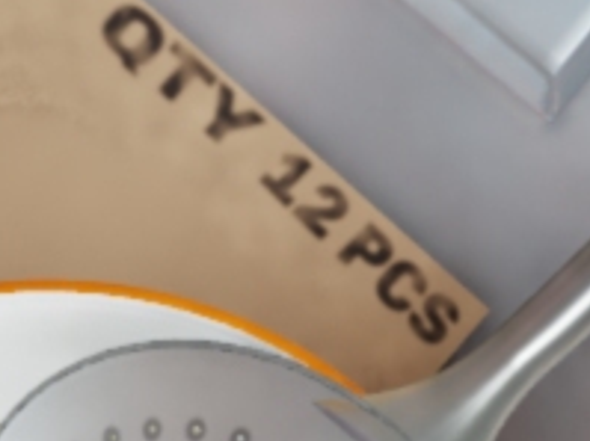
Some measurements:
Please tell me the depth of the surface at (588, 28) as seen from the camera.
approximately 332 millimetres

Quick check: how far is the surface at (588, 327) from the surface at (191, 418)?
approximately 91 millimetres

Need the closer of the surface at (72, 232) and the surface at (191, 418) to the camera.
the surface at (191, 418)

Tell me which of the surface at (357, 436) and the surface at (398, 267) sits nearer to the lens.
the surface at (357, 436)

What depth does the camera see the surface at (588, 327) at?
approximately 283 millimetres

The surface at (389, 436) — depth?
approximately 263 millimetres

